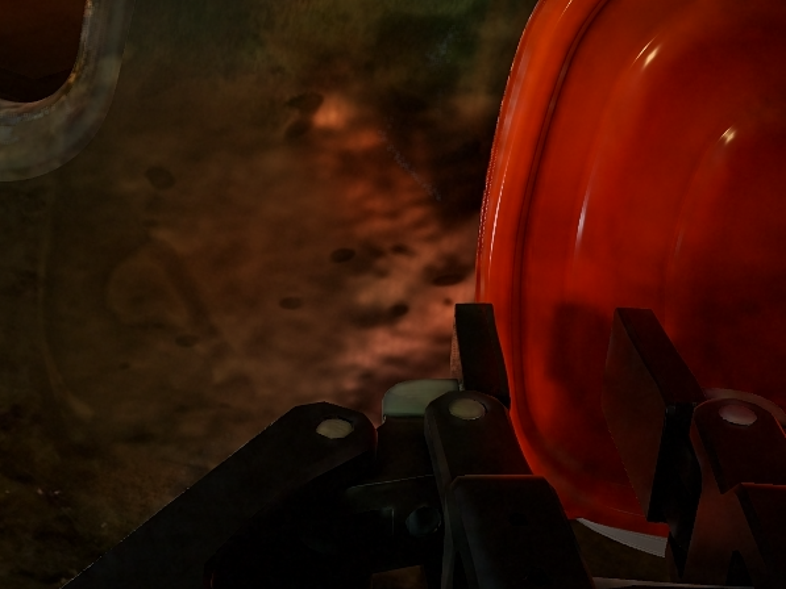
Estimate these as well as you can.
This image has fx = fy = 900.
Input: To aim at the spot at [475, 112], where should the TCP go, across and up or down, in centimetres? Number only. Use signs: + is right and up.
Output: (-0.3, 1.6)
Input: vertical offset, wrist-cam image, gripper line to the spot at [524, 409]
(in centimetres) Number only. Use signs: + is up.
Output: -3.5
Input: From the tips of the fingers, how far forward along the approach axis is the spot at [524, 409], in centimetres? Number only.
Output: 3.7
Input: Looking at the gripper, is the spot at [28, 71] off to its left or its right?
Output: left
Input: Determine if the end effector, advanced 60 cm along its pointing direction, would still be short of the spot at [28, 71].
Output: No
